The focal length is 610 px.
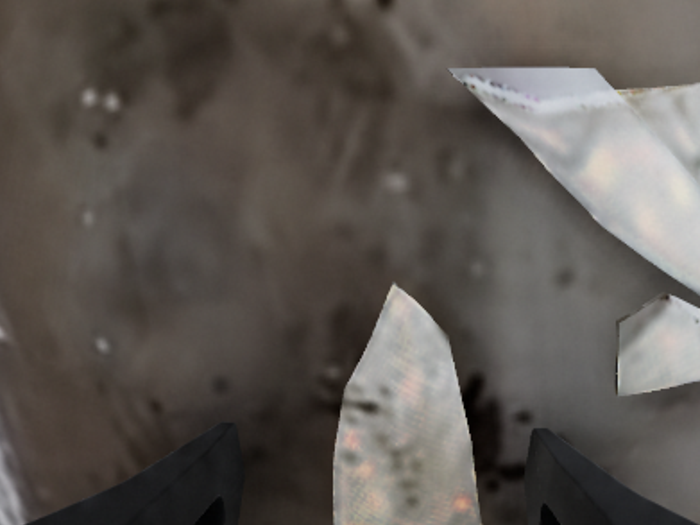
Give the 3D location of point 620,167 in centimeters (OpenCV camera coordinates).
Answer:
(4.5, -1.6, 9.5)

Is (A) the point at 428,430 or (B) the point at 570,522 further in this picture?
(A) the point at 428,430

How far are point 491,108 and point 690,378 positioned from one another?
6.4 centimetres

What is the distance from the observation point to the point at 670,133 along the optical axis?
95mm

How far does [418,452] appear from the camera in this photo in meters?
0.11

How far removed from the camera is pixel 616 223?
9.7cm

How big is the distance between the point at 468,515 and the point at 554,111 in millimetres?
78

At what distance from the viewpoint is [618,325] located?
0.338ft

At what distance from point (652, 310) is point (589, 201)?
0.03 metres

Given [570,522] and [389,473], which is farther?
[389,473]

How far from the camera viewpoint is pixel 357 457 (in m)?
0.11

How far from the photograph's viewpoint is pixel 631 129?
9.3 cm

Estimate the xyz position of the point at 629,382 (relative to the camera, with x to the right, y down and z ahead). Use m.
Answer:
(0.052, 0.023, 0.104)

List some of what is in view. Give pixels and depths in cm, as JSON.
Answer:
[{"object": "flat white shard", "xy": [670, 352], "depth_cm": 10.2}]

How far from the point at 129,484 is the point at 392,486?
52mm

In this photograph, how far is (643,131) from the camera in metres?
0.09

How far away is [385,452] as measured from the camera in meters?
0.11

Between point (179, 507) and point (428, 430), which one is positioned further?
point (428, 430)
